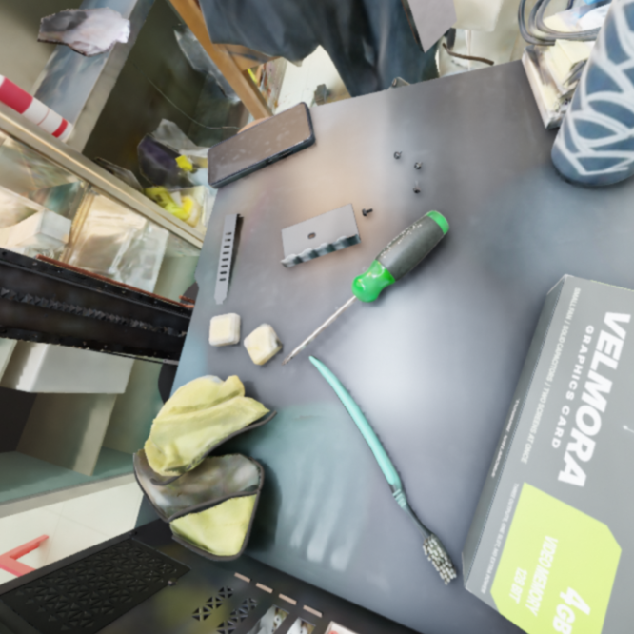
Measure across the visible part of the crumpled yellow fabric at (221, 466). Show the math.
True span ≈ 11.3 cm
Edges: (144, 446), (264, 478)
Span in pixels = √((264 - 144)² + (478 - 446)²) = 124 px
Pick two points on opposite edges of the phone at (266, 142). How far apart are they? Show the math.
True span ≈ 16.8 cm
Edges: (207, 172), (312, 120)
Span in pixels = √((312 - 207)² + (172 - 120)²) = 117 px
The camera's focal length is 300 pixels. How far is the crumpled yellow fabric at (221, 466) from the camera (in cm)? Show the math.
Depth = focal length × true span / span in pixels = 300 × 11.3 / 124 = 27.3 cm
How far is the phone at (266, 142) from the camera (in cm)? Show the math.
Depth = focal length × true span / span in pixels = 300 × 16.8 / 117 = 43.1 cm
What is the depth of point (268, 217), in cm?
38.6
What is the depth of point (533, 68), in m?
0.31
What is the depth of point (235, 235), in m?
0.40
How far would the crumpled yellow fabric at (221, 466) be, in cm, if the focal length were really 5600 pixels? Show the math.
Depth = focal length × true span / span in pixels = 5600 × 11.3 / 124 = 510.3 cm
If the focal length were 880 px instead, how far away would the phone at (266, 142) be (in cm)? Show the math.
Depth = focal length × true span / span in pixels = 880 × 16.8 / 117 = 126.4 cm
